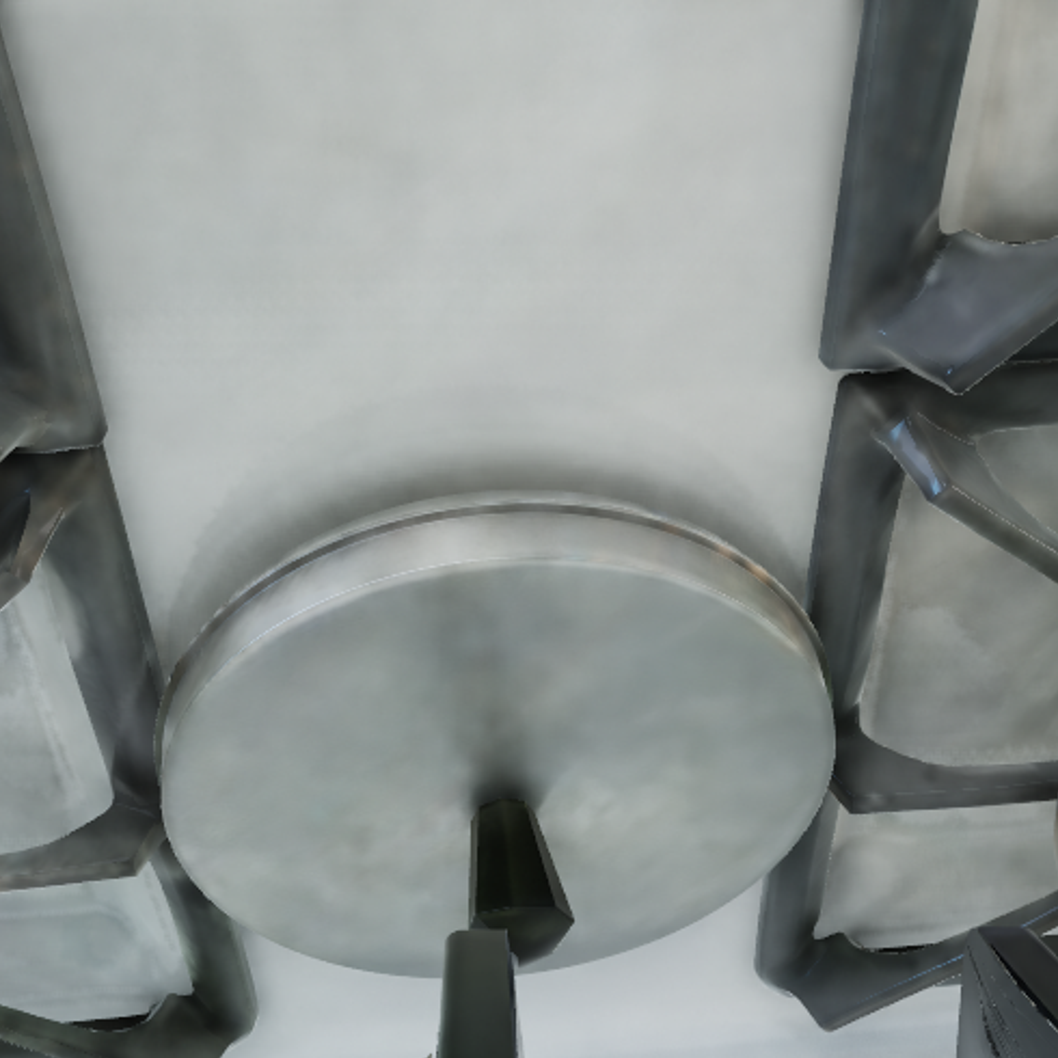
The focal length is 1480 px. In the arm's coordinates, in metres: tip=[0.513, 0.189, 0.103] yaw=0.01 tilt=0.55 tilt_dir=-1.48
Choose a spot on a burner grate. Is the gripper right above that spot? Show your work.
Burner grate: pixel (972, 290)
Spot straight below the gripper: (580, 313)
Offset right in the image: about 0.068 m
Offset up in the image: about 0.010 m
Image right, in the arm's axes = (cos(yaw), sin(yaw)) = (cos(0.01), sin(0.01)) = (1.000, 0.010)
Image up, in the arm's axes = (-sin(yaw), cos(yaw)) = (-0.010, 1.000)
Move = offset right * image right + offset up * image up = 0.068 * (1.000, 0.010) + 0.010 * (-0.010, 1.000) = (0.068, 0.011) m
Goal = tip + move = (0.513, 0.189) + (0.068, 0.011) = (0.581, 0.200) m
Length of the move = sqrt(0.068^2 + 0.011^2) = 0.069 m
Lined up (within 0.02 m)? 0.069 >= 0.02, so no
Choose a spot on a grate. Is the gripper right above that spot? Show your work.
Grate: pixel (9, 502)
Spot straight below the gripper: (580, 313)
Offset right in the image: about -0.114 m
Offset up in the image: about -0.035 m
Image right, in the arm's axes = (cos(yaw), sin(yaw)) = (cos(0.01), sin(0.01)) = (1.000, 0.010)
Image up, in the arm's axes = (-sin(yaw), cos(yaw)) = (-0.010, 1.000)
Move = offset right * image right + offset up * image up = -0.114 * (1.000, 0.010) + (-0.035) * (-0.010, 1.000) = (-0.114, -0.036) m
Goal = tip + move = (0.513, 0.189) + (-0.114, -0.036) = (0.399, 0.153) m
Length of the move = sqrt((-0.114)^2 + (-0.036)^2) = 0.120 m
Lined up (within 0.02 m)? 0.120 >= 0.02, so no
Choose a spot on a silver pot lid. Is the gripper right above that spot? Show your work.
Silver pot lid: pixel (363, 754)
Spot straight below the gripper: (580, 313)
Offset right in the image: about -0.046 m
Offset up in the image: about -0.091 m
Image right, in the arm's axes = (cos(yaw), sin(yaw)) = (cos(0.01), sin(0.01)) = (1.000, 0.010)
Image up, in the arm's axes = (-sin(yaw), cos(yaw)) = (-0.010, 1.000)
Move = offset right * image right + offset up * image up = -0.046 * (1.000, 0.010) + (-0.091) * (-0.010, 1.000) = (-0.045, -0.091) m
Goal = tip + move = (0.513, 0.189) + (-0.045, -0.091) = (0.468, 0.098) m
Length of the move = sqrt((-0.045)^2 + (-0.091)^2) = 0.102 m
Lined up (within 0.02 m)? 0.102 >= 0.02, so no
